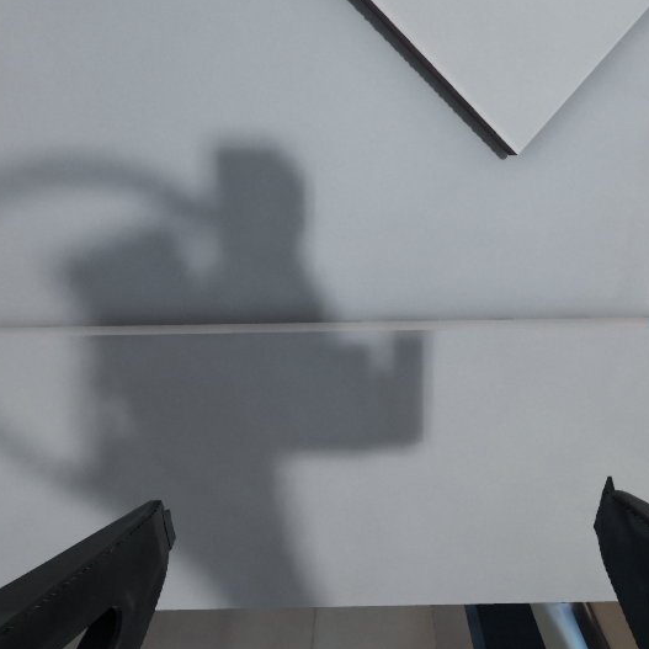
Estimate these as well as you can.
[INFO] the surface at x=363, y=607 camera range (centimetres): 99.2
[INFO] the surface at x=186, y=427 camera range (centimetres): 23.4
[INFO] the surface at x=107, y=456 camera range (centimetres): 24.5
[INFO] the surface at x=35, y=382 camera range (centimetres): 23.3
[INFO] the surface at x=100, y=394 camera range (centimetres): 23.2
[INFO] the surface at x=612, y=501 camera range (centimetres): 7.6
